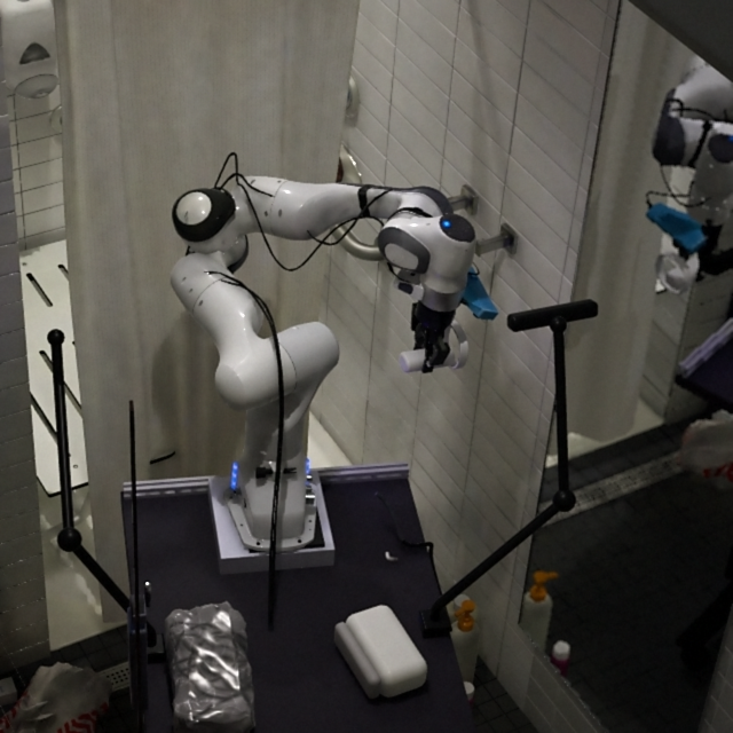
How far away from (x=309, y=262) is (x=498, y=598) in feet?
3.01

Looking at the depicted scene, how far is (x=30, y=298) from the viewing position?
4746mm

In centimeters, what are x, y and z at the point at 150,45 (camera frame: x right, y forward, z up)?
(-42.3, 362.1, 63.0)

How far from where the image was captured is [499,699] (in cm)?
447.0

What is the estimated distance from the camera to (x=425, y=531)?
4640mm

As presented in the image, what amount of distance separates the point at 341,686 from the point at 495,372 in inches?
38.65

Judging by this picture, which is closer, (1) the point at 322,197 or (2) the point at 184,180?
(1) the point at 322,197

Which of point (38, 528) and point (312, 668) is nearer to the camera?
point (312, 668)

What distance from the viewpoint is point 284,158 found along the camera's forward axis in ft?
13.11

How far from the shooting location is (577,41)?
11.229ft

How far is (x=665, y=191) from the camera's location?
3.30 meters

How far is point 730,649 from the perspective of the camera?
3.56 m

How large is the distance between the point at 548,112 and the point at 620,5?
1.193 ft

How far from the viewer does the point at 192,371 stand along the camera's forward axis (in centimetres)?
415.3

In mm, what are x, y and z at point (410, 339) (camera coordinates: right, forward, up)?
(105, 4399, 64)

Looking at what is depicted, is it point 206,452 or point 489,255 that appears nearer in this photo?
point 489,255

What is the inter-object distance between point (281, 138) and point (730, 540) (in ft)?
4.15
